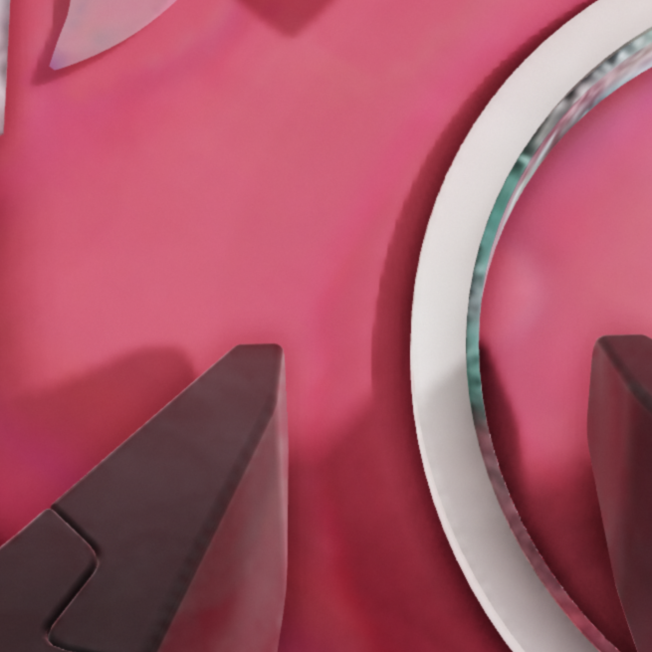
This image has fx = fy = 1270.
Input: Can you tell how far the surface at (368, 164) is from the camera?
Output: Estimated at 5.3 inches.
Input: Which is further off, the surface at (260, 488) or the surface at (56, 428)?
Output: The surface at (56, 428) lies farther out.
Input: distance from camera to the surface at (195, 44)?
Output: Looks like 5.4 inches.
